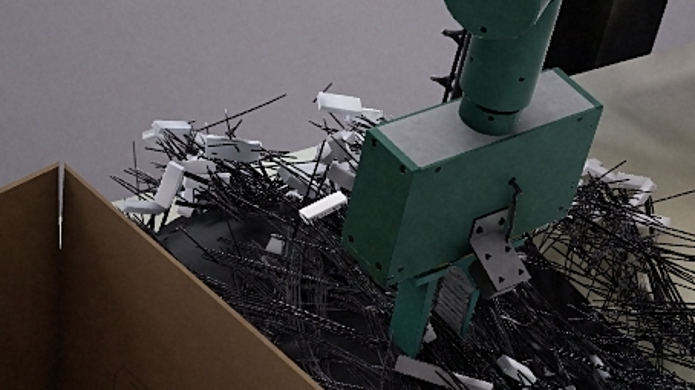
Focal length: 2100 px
- How far would I have to move to get from the spot at (42,213) to the spot at (227,214) in a straight line in feet?
- Roughly 0.8ft.
- distance the spot at (207,179) and the spot at (92,22)
(in feet)
- Roughly 5.6ft.
- What margin of depth does the spot at (92,22) have over the spot at (207,179) in feet?
- Roughly 5.4ft.
- Estimate the distance between the camera and the spot at (42,213). (in feet)
- Roughly 4.2ft.
- Can you tell how far the spot at (146,32) is from the camera in feet?
- Roughly 10.3ft.
